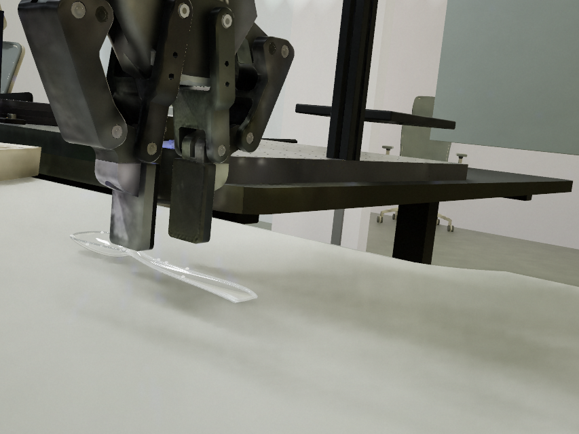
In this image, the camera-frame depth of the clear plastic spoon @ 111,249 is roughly 0.321m.
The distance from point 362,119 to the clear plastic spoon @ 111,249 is 0.539m.
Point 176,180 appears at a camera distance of 0.327m.
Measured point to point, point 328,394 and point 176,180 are 0.166m apart.
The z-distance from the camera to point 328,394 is 0.189m.
